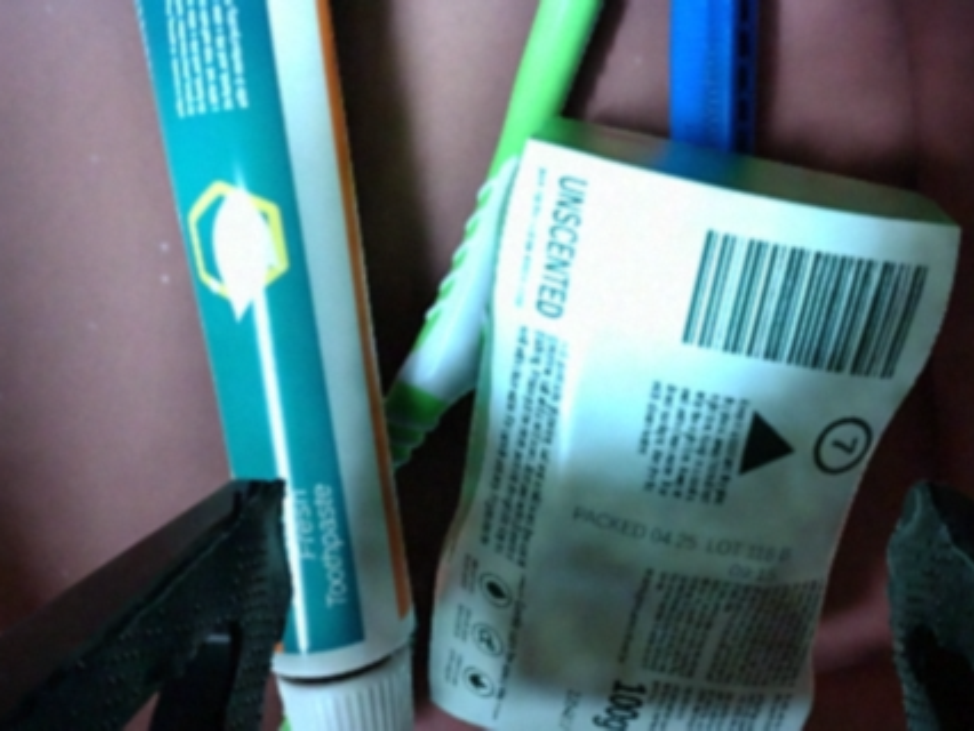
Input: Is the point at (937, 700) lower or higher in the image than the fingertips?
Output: The point at (937, 700) is lower in the image.
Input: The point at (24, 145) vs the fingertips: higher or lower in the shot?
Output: In the shot, the point at (24, 145) appears higher than the fingertips.
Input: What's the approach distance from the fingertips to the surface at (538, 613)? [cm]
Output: Close to 0.7 cm.
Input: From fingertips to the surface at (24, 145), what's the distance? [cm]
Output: It measures 9.7 cm.
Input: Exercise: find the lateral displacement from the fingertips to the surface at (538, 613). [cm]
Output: Roughly 0.6 cm to the left for the surface at (538, 613).
